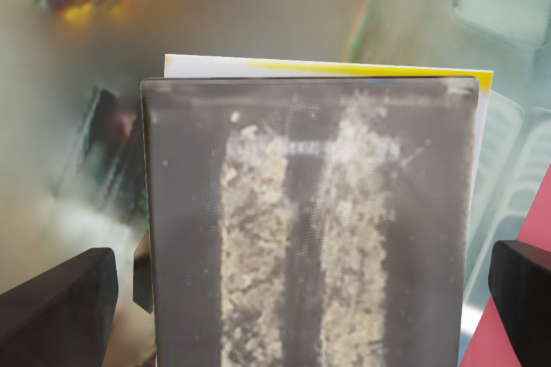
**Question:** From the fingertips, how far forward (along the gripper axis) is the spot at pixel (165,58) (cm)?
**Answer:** 0.9 centimeters

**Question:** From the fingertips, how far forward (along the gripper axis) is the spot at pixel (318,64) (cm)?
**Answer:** 0.7 centimeters

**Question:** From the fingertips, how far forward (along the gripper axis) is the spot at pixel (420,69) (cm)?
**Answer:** 0.7 centimeters

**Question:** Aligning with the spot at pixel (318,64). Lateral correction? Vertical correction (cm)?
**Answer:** right by 0.2 centimeters, up by 3.9 centimeters

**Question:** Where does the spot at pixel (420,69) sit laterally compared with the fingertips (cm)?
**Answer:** right by 2.1 centimeters

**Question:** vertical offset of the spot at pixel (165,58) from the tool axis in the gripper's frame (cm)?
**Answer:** up by 3.9 centimeters

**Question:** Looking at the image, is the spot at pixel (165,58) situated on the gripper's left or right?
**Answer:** left

